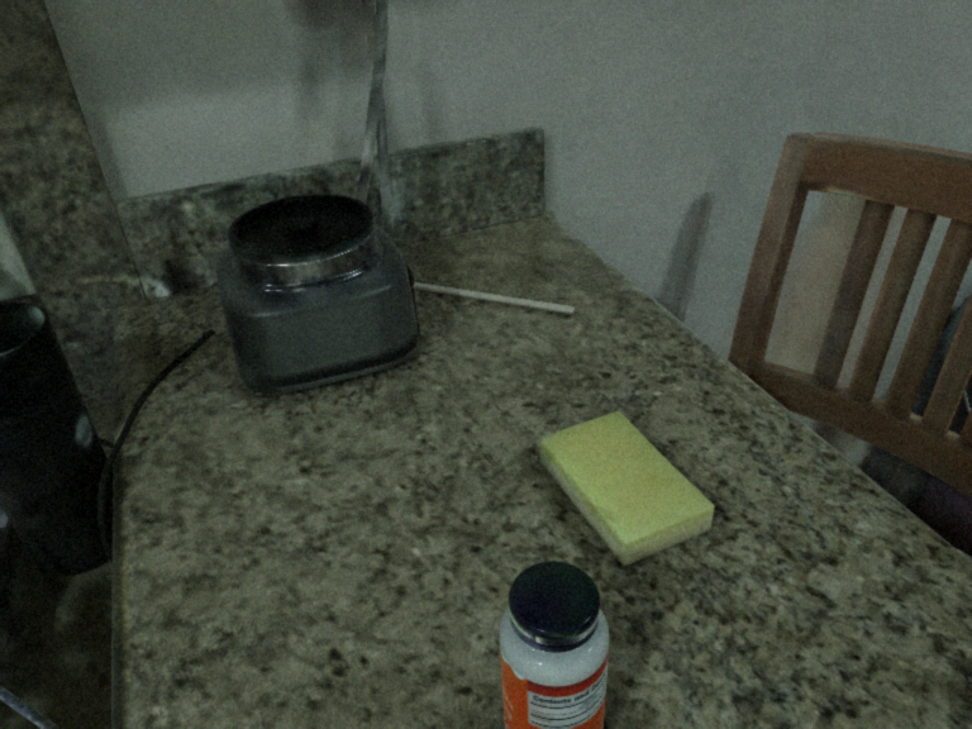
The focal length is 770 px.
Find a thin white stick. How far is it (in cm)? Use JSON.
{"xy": [452, 291], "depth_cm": 77.4}
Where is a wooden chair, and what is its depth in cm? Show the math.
Location: (878, 424)
Edge pixels: (849, 135), (849, 434)
Span in the image = 434 - 135 = 299 px
Physical span ~ 37.7 cm
Distance from the camera = focal length * physical span / span in the image = 770 * 37.7 / 299 = 97.1 cm
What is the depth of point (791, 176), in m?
0.926
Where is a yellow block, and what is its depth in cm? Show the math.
Location: (591, 476)
Edge pixels: (583, 516), (661, 454)
Span in the image = sqrt((661 - 583)**2 + (516 - 454)**2) = 100 px
Physical span ~ 7.1 cm
Distance from the camera = focal length * physical span / span in the image = 770 * 7.1 / 100 = 54.7 cm
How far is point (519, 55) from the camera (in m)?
0.833
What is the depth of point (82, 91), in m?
0.697
